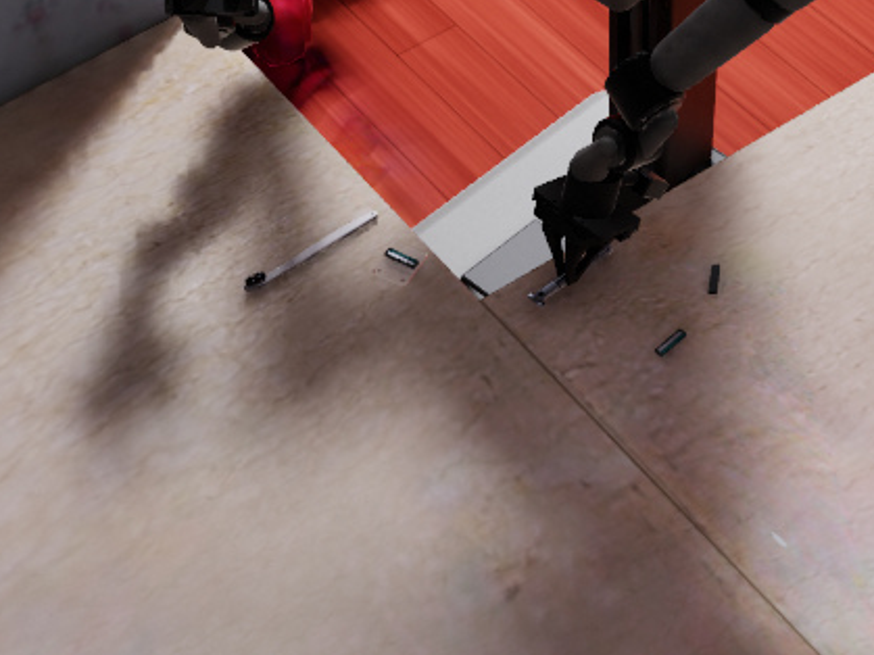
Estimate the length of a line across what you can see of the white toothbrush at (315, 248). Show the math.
True size ~ 17.8 cm
Opposite edges: (244, 287), (377, 215)
Size in pixels = sqrt((377 - 244)**2 + (287 - 215)**2) = 151 px
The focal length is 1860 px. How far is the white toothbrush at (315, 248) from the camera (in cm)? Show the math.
Distance = focal length * true size / size in pixels = 1860 * 17.8 / 151 = 219.3 cm
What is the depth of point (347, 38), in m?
3.229
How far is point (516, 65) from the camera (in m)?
3.149
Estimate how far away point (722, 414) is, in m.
1.898
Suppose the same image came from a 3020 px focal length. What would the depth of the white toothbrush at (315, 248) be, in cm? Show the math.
Distance = focal length * true size / size in pixels = 3020 * 17.8 / 151 = 356.0 cm
